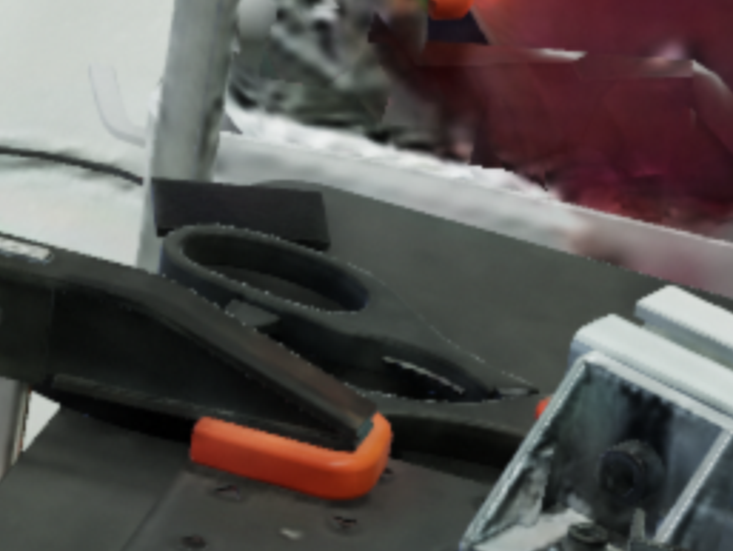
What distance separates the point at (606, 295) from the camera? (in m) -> The distance from the camera to the point at (606, 295) is 1.5 m.
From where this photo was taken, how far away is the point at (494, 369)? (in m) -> The depth of the point at (494, 369) is 1.4 m.
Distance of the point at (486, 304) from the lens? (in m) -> The camera is separated from the point at (486, 304) by 1.5 m.
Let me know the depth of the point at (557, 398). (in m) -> The camera sees the point at (557, 398) at a depth of 1.3 m.
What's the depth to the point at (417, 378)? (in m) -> In camera coordinates, the point at (417, 378) has a depth of 1.4 m.
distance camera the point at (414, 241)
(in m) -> The point at (414, 241) is at a depth of 1.5 m.
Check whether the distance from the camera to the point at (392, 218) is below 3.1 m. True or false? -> True.
